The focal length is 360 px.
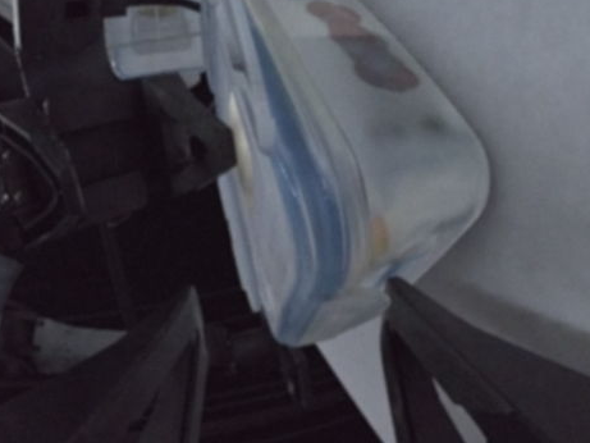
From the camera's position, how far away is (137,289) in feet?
4.22

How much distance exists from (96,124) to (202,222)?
3.881ft

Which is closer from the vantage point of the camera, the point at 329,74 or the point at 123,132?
the point at 329,74

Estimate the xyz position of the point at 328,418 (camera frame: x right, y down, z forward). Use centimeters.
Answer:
(14.8, 83.5, 136.9)

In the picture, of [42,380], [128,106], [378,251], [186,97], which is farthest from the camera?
[42,380]

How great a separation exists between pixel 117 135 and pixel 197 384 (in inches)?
5.30

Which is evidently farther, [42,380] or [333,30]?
[42,380]

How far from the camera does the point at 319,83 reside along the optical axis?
3.01 inches

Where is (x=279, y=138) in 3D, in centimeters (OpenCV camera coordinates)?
(-0.3, -1.5, 6.2)

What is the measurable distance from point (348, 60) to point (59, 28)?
0.14 meters

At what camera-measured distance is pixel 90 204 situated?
0.16m

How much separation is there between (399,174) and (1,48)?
25.3 cm

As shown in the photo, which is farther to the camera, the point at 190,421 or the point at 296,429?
the point at 296,429

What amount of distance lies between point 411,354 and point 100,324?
4.917 feet

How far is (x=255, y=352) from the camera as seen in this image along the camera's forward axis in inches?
18.78

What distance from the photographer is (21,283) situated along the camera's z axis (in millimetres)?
1121

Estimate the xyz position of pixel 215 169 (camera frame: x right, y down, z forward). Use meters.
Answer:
(-0.029, -0.019, 0.128)

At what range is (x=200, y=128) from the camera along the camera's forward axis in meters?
0.13

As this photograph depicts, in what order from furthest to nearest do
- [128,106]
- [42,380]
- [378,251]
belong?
1. [42,380]
2. [128,106]
3. [378,251]

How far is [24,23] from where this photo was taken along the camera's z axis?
10.9 centimetres

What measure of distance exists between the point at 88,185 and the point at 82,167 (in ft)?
0.03

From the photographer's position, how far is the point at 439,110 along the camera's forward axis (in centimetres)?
7.8

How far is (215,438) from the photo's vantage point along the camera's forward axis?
1282 mm
